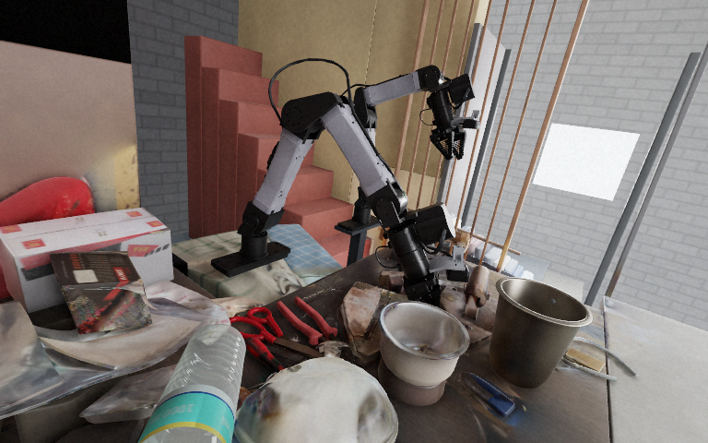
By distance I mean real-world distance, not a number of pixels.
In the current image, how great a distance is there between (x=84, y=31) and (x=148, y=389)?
0.585m

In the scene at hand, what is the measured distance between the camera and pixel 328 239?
2119mm

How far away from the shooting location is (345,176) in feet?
7.522

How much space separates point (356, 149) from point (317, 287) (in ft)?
1.086

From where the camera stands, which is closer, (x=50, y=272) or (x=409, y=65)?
(x=50, y=272)

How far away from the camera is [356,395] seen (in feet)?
1.194

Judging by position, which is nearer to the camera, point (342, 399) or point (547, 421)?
point (342, 399)

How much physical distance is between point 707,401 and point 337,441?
697 mm

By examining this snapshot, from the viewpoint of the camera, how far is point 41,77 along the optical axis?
52.2cm

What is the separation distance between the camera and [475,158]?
2201 mm

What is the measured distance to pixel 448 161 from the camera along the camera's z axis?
5.979 ft

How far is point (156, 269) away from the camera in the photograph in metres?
0.627

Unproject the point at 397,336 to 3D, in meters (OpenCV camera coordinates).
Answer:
(0.075, 0.197, 0.555)

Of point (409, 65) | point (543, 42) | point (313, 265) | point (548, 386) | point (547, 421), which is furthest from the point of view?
point (409, 65)

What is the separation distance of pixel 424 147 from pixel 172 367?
173.8 centimetres

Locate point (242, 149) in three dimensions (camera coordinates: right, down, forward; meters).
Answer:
(-0.725, -0.466, 2.108)

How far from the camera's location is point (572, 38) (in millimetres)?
1383
